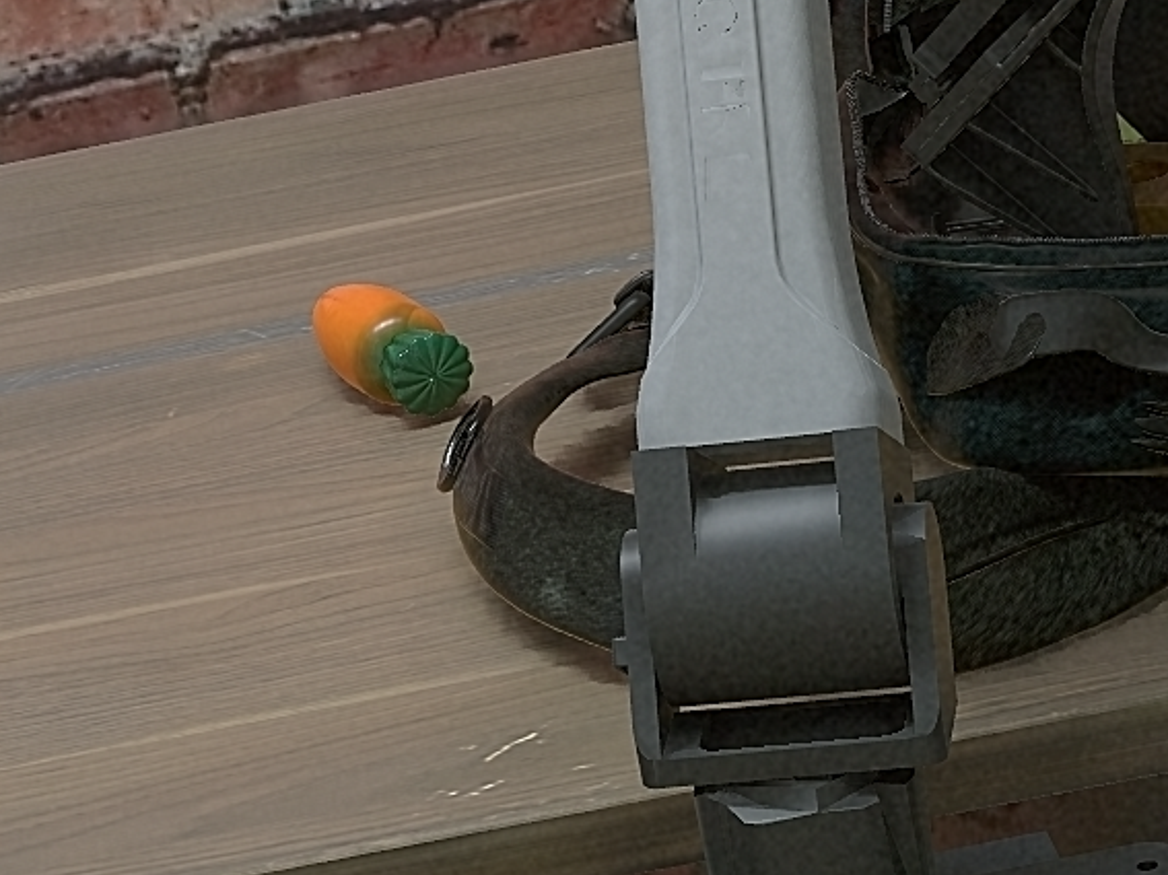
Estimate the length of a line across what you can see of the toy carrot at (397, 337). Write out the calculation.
True size ~ 3.6 cm
Edges: (362, 391), (420, 304)
Apparent size = sqrt((420 - 362)**2 + (391 - 304)**2) = 105 px
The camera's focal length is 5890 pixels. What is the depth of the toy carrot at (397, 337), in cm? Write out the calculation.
Distance from the camera = focal length * true size / apparent size = 5890 * 3.6 / 105 = 201.9 cm
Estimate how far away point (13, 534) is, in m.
2.03
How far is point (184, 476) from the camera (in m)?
2.05
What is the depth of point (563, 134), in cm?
232.5
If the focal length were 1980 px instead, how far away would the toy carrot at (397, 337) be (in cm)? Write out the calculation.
Distance from the camera = focal length * true size / apparent size = 1980 * 3.6 / 105 = 67.9 cm
